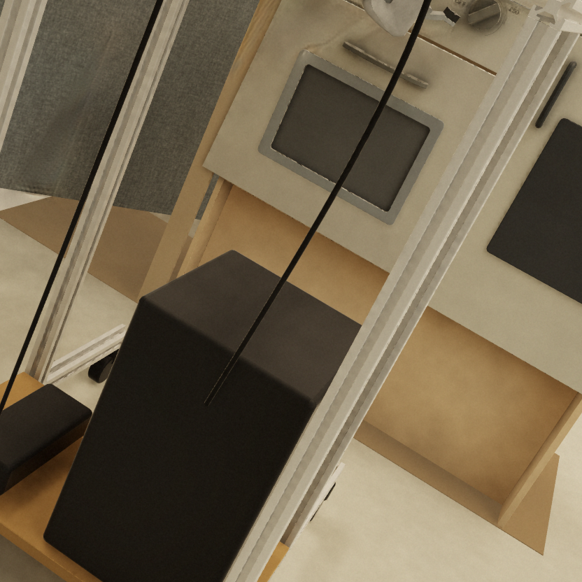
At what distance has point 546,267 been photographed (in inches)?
45.31

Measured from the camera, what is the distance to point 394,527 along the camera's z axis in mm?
1164

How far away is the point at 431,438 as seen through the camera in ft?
4.391

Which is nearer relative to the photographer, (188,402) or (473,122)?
(473,122)

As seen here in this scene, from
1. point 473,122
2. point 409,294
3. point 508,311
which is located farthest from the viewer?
point 508,311

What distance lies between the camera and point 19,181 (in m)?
1.540

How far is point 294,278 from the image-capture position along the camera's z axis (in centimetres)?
135.0

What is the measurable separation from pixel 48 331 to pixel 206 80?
2.616 feet

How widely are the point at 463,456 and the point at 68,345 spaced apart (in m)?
0.607

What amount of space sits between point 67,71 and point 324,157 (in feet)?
1.729

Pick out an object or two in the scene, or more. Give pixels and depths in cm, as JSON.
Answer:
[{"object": "gray stove knob", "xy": [483, 18], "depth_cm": 108.2}]

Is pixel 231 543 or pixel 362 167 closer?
pixel 231 543

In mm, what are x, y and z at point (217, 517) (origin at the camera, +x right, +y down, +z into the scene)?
(-58, 180, 696)

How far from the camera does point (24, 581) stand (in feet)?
2.749

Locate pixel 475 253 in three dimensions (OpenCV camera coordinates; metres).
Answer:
(0.250, -0.051, 1.182)

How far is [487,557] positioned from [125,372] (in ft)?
2.324

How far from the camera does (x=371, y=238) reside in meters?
1.225

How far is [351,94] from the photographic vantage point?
1.184 meters
